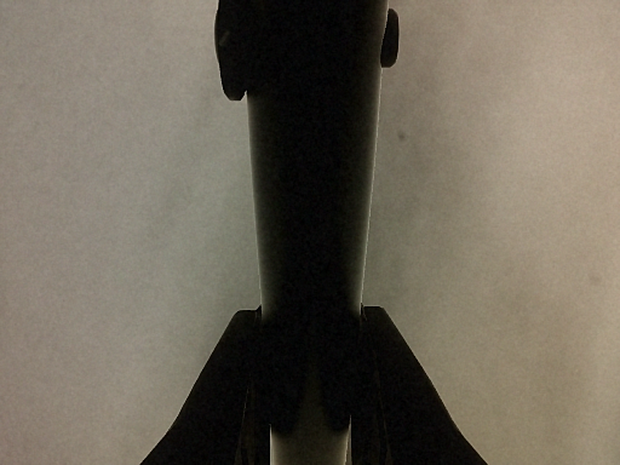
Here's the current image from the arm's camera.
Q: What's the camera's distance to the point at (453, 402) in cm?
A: About 18.9 cm
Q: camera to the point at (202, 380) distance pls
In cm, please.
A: About 8.7 cm
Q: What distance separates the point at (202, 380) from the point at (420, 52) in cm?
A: About 14.5 cm
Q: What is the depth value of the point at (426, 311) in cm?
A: About 19.3 cm
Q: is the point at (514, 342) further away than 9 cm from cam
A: Yes
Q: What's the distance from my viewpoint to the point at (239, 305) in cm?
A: About 19.3 cm
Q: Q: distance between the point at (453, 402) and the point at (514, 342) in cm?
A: About 2.4 cm
